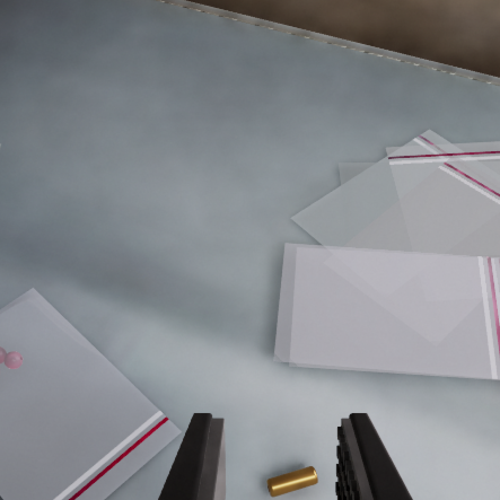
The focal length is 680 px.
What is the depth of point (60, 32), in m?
0.45
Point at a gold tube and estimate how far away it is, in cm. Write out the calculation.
Position in the image: (287, 483)
Endpoints: (267, 489), (317, 473)
Span in the image = √((317 − 267)² + (489 − 473)²) = 52 px
Real span ≈ 2.0 cm
Depth = focal length × real span / span in the image = 680 × 2.0 / 52 = 26.2 cm
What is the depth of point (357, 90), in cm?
41.5
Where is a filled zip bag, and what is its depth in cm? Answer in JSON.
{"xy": [26, 356], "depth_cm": 29.4}
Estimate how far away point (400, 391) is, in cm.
29.3
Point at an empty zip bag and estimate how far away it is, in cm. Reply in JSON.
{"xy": [323, 317], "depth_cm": 30.7}
